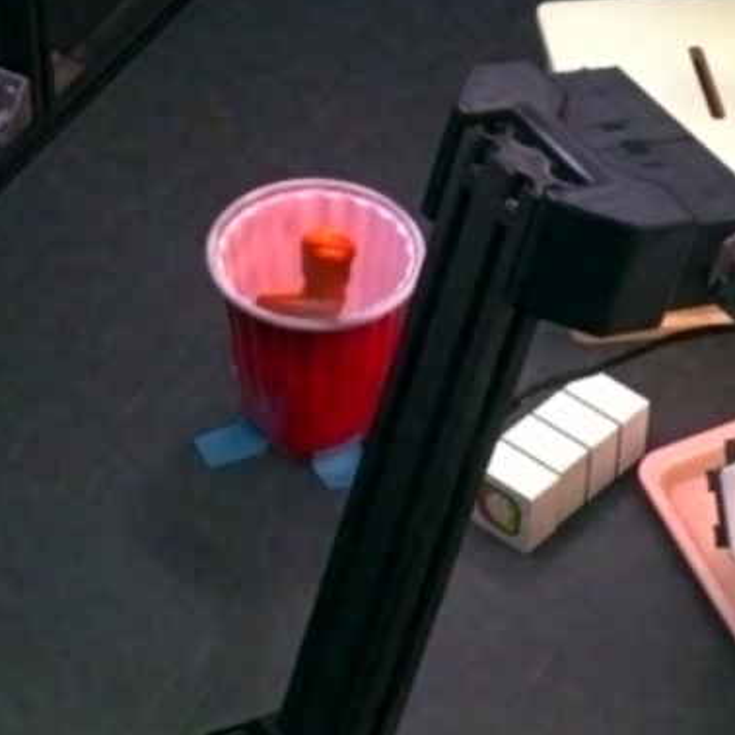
nearer the camera? point (x=570, y=113) or point (x=61, y=582) Point (x=570, y=113).
nearer the camera? point (x=76, y=67) or point (x=697, y=687) Point (x=697, y=687).
Estimate depth: the white block at (x=572, y=424). Measure in cm. A rough figure will do. 147 cm.
What is the distance between the camera and point (x=257, y=510)? Measure in cm. A rough figure will do. 147 cm.
Distance of point (x=557, y=529) from the lens? Measure in cm. A rough figure will do. 147 cm.
